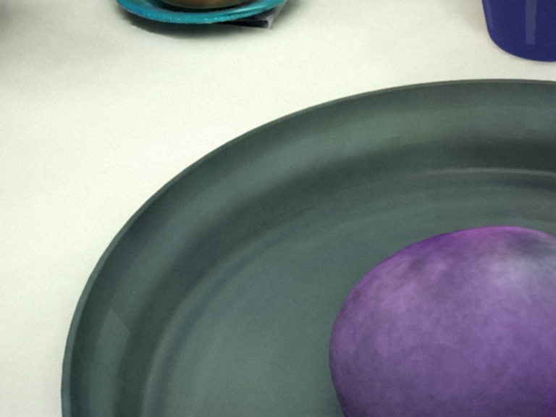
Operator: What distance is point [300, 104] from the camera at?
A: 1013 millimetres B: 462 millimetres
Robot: B
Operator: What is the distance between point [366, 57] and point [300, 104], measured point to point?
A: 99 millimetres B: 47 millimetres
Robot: B
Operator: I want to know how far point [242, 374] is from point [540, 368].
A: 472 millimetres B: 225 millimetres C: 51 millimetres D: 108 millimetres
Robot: D
